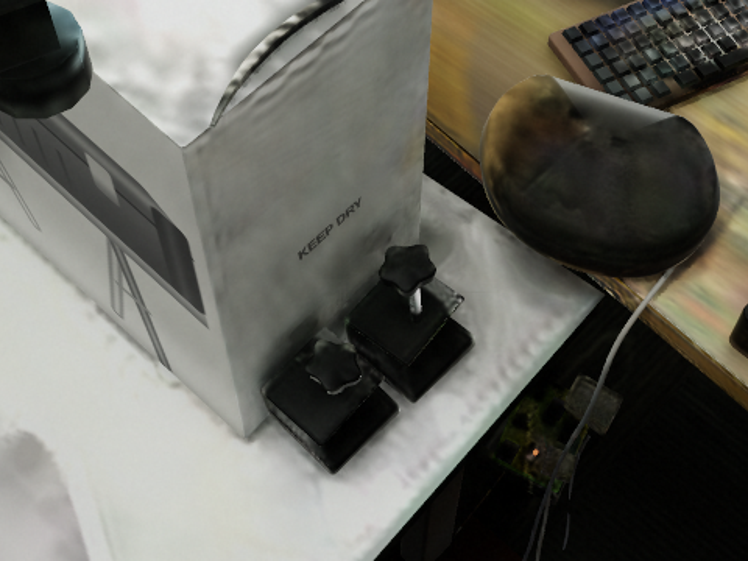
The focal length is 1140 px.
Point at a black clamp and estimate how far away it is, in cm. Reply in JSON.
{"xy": [391, 321], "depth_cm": 101.9}
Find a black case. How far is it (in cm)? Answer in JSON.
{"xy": [572, 201], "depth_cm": 96.0}
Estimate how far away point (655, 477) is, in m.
1.700
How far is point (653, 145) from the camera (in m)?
1.001
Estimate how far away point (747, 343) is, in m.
0.937
